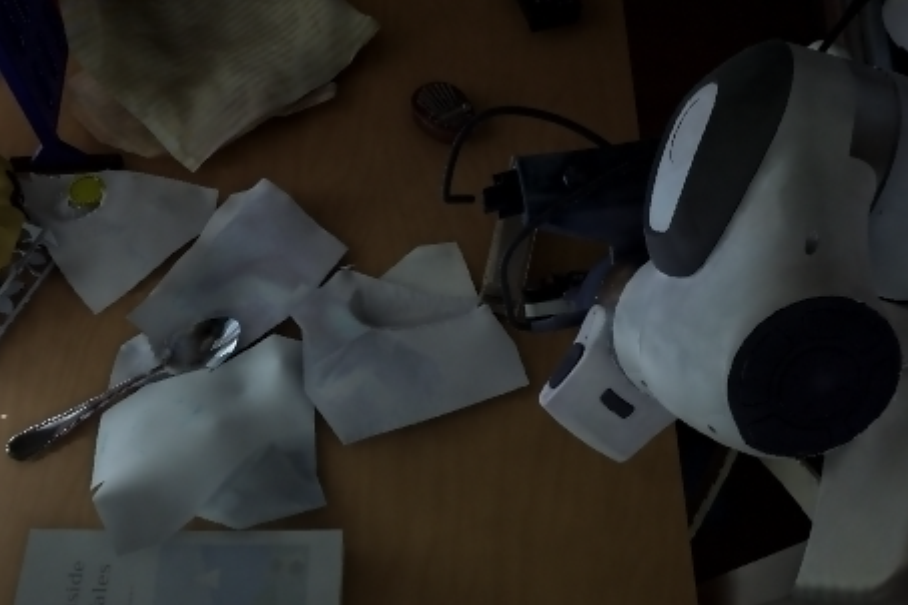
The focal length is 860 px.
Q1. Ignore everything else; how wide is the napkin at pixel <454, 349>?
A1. approximately 15.7cm

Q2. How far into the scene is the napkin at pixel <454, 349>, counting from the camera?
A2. approximately 68.5cm

